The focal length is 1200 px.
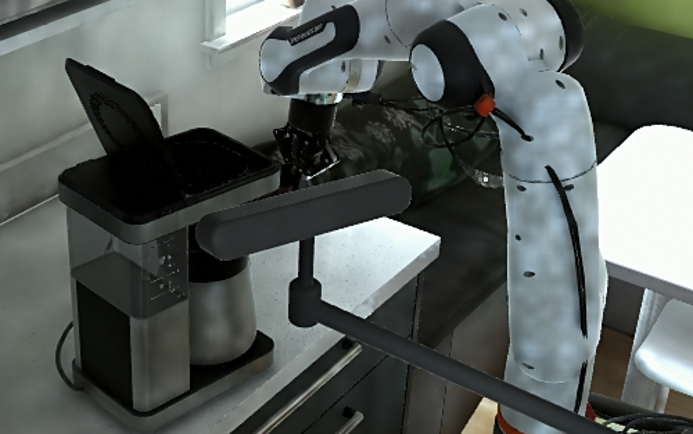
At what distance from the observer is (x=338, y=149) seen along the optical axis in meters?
2.817

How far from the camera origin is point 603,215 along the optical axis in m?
2.622

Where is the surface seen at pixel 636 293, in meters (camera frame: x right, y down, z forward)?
(0.839, 0.220, 3.469)

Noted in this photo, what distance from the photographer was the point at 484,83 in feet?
4.415

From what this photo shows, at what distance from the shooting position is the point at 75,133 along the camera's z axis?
220.1 cm

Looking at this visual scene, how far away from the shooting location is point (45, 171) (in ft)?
7.066

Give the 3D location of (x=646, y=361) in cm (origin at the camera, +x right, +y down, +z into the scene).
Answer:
(60.9, 29.3, 243.6)

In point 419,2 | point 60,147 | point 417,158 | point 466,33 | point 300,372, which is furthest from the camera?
point 417,158

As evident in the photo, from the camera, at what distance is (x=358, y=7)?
155.5 centimetres

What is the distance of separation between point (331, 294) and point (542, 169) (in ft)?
2.240

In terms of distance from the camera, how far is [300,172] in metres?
1.951

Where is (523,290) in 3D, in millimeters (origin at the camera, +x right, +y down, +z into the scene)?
(208, 87, 1414)

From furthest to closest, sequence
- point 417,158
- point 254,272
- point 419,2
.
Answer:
point 417,158
point 254,272
point 419,2

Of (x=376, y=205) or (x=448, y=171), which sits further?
(x=448, y=171)

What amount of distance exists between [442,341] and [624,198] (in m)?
0.520

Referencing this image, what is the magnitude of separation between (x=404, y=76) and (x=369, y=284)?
128.1 centimetres

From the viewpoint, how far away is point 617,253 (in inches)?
97.84

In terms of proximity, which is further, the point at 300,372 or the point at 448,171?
the point at 448,171

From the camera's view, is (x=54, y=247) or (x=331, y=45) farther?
(x=54, y=247)

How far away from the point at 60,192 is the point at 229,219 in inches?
29.34

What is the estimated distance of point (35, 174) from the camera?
2.134 metres

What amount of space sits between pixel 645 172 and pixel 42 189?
1.415 metres

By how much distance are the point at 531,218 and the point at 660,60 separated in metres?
2.293
